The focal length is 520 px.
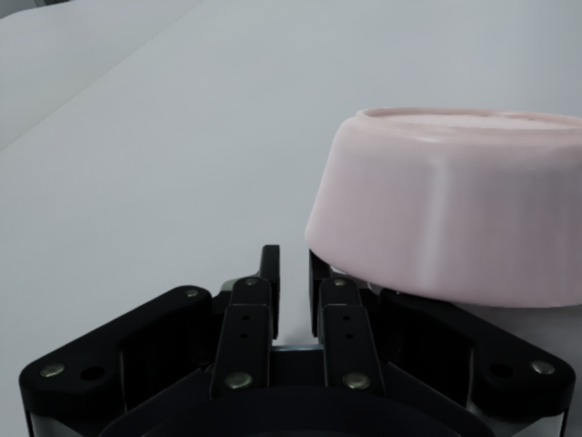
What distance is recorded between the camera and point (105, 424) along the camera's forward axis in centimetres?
11.7

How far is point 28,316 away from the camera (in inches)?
10.96

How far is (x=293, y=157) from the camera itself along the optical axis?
1.124ft

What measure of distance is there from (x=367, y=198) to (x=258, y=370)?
2.86 inches

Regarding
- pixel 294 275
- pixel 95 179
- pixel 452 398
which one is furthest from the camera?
pixel 95 179

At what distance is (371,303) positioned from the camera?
165 millimetres

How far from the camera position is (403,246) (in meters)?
0.158

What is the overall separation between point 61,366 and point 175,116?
34.7 centimetres

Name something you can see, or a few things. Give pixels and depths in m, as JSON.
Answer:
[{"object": "pink bowl", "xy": [375, 210], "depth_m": 0.164}]

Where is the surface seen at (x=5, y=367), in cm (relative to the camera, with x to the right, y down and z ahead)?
(-13.7, 7.1, 25.1)

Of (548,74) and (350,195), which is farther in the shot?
(548,74)

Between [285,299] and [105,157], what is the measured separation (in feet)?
0.799

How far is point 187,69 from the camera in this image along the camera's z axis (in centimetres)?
53.9

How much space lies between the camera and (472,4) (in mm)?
488

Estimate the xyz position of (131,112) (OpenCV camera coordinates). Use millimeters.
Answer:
(-146, -97, 481)

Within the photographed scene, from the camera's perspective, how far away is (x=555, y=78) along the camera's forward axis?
1.119 feet

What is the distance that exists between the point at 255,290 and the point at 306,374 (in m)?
0.041

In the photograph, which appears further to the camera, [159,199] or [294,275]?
[159,199]
